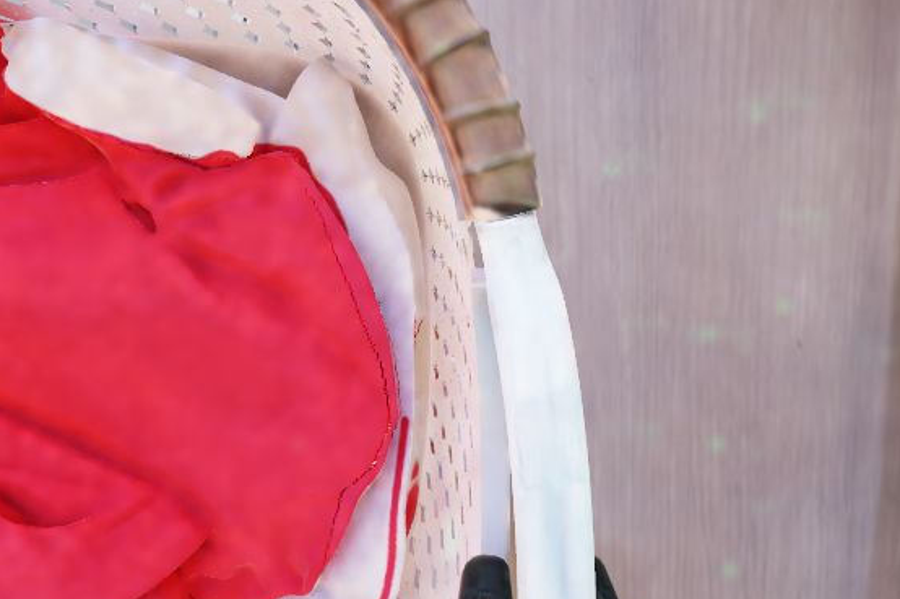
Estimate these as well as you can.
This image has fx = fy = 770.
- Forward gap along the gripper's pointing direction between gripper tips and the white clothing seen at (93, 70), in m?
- 0.12m
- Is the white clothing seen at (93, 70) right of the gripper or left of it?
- Left
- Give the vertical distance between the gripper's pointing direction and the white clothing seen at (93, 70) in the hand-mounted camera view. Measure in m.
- Up 0.03m
